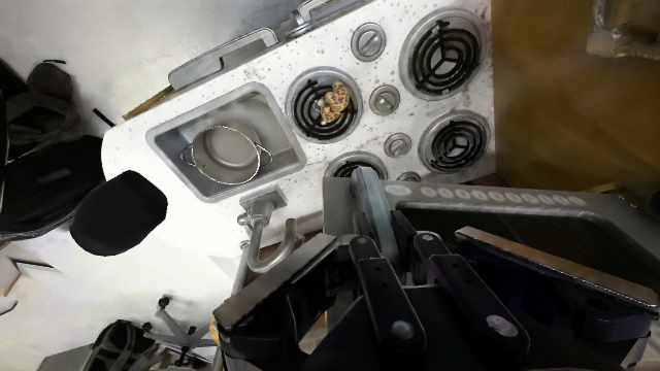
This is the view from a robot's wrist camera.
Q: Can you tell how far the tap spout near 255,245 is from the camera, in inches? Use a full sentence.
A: Measured from the camera, the tap spout near 255,245 is 18.3 in away.
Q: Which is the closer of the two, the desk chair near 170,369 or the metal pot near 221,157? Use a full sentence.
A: Depth-wise, of the desk chair near 170,369 and the metal pot near 221,157, the nearer is the metal pot.
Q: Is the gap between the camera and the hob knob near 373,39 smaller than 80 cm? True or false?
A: true
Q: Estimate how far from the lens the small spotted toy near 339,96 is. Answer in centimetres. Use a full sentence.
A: Relative to the camera, the small spotted toy near 339,96 sits at a depth of 39.3 cm.
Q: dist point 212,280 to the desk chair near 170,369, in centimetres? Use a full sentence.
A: The distance of point 212,280 from the desk chair near 170,369 is about 48.8 cm.
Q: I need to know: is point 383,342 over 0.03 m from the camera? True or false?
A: true
